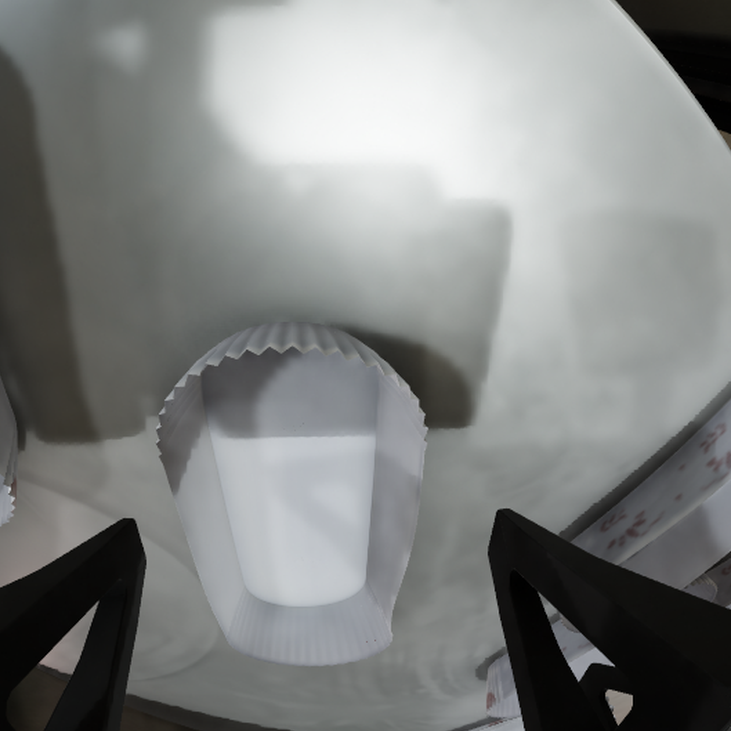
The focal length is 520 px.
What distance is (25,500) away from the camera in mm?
154

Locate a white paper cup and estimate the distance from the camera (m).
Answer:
[311, 469], 0.157 m

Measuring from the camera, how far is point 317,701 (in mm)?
274

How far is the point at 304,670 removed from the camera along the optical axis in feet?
0.802

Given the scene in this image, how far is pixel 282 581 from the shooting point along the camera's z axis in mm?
190

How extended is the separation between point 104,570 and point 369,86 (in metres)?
0.112

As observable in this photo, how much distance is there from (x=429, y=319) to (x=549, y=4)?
0.274 ft

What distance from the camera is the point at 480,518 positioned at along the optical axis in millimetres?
182

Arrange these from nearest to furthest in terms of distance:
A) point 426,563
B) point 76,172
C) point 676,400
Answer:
point 76,172 < point 676,400 < point 426,563

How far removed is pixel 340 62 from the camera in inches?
3.78

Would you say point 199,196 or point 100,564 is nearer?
point 100,564

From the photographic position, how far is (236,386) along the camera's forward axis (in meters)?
0.136

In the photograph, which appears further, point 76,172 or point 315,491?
point 315,491

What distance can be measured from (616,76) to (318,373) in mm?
108

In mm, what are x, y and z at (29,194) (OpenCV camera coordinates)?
(-78, -41, 100)

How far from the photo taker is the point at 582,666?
0.853ft

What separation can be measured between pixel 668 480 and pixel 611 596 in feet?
0.431

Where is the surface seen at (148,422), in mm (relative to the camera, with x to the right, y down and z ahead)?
(-63, 16, 141)
